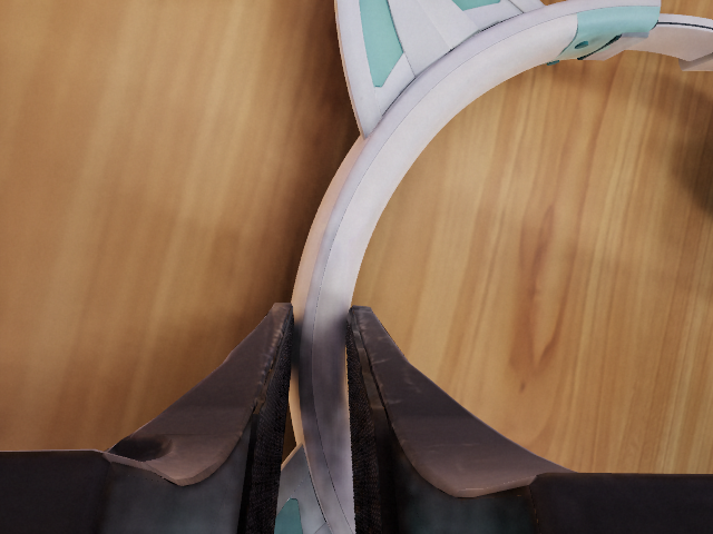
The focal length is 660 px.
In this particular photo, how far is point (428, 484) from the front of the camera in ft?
0.201

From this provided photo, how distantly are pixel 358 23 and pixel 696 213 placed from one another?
5.64 inches

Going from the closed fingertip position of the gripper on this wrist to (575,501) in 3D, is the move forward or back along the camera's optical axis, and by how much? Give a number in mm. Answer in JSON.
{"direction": "back", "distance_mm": 109}

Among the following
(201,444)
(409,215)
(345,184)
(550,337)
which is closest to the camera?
(201,444)

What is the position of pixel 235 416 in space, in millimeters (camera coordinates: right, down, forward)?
(-15, 19, 84)

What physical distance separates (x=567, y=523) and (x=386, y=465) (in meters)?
0.053

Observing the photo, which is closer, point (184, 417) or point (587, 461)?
point (184, 417)

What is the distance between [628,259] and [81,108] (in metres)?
0.166

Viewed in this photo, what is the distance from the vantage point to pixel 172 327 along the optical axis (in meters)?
0.157

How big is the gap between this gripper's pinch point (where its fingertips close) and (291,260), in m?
0.028

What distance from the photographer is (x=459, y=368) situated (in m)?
0.189

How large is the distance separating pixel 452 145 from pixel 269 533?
116 mm

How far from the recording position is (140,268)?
154 mm

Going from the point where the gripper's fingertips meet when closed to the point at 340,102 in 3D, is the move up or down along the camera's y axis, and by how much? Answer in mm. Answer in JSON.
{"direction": "up", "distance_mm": 49}

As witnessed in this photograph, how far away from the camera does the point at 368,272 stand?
176 mm

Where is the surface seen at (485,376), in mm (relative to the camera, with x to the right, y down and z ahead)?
(38, 32, 192)

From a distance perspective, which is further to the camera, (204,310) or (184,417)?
(204,310)

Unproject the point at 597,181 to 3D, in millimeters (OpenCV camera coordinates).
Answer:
(76, -27, 205)

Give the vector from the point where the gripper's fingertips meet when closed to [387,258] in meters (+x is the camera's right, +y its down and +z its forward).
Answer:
(0.016, -0.008, 0.036)

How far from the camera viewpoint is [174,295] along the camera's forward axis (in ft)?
0.516

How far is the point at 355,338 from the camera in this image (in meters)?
0.124

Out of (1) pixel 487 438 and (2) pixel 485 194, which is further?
(2) pixel 485 194

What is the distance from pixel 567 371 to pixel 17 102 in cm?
16.7

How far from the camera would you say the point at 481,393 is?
0.629ft

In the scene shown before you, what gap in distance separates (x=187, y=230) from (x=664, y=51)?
0.139 m

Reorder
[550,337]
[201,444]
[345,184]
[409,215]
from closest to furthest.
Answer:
[201,444] → [345,184] → [409,215] → [550,337]

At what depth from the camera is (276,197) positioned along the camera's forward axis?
16.6 centimetres
